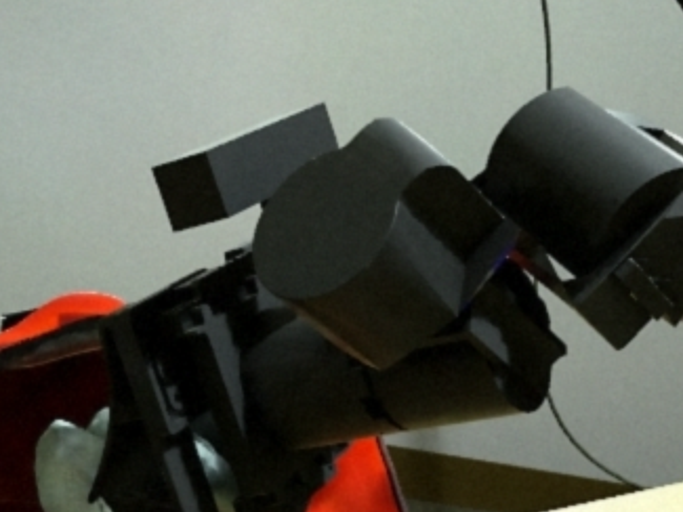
Q: What's the distance between the spot at (1, 219) and the spot at (32, 168)? Use metres. Tell me briefly.
A: Straight line: 0.10 m.
Q: Which is nearer to the camera, would you say: the spot at (274, 145) or the spot at (32, 168)? Tell me briefly.
A: The spot at (274, 145), by the look of it.
Q: Give me the range from the camera to the spot at (1, 259). Use metres. Tell me briefly.
A: Depth: 2.33 m.
Q: distance camera the spot at (11, 135)
Use metres. Answer in a sentence.
A: It's roughly 2.24 m from the lens.
Q: How far would I have to move to get from the spot at (110, 212) to the spot at (32, 361) in a straight line? Use metres. Answer in a sentence.
A: That's roughly 1.57 m.
